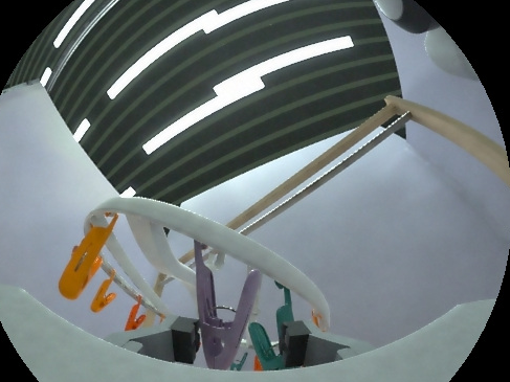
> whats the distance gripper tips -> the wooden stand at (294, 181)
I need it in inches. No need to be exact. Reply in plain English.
Estimated at 8 inches.
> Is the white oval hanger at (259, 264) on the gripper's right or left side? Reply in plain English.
Should be right.
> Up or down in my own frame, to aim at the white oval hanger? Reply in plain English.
The answer is up.
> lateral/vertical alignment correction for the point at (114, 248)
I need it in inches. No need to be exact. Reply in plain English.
Slide 5 inches left and 1 inch up.
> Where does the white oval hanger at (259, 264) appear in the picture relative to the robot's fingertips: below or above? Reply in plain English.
The white oval hanger at (259, 264) appears above the robot's fingertips in the picture.
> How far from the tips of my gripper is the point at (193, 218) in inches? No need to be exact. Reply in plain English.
Around 3 inches, I'd say.
